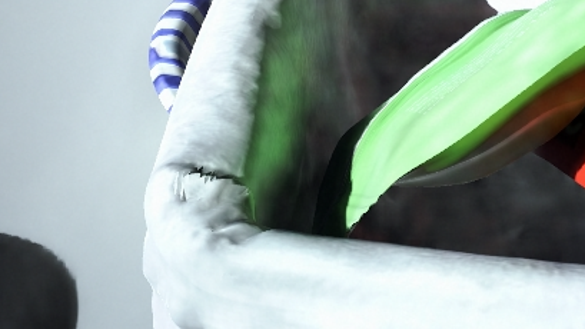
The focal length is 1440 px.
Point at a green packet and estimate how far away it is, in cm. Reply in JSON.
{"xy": [484, 95], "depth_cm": 28.3}
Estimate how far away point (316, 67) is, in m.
0.37
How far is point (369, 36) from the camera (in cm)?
41.5
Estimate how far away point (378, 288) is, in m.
0.26
